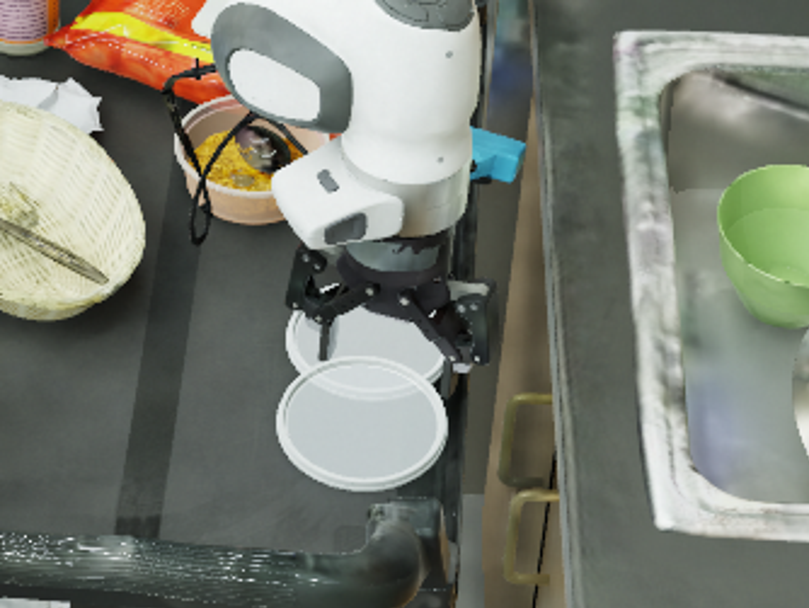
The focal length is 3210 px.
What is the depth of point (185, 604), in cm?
217.1
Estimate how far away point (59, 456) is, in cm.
222.3
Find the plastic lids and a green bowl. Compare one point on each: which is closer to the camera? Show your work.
Plastic lids: pixel (345, 396), depth ≈ 228.3 cm
Green bowl: pixel (802, 267), depth ≈ 257.2 cm
Comparison: 228.3 < 257.2
Answer: plastic lids
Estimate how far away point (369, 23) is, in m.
2.052
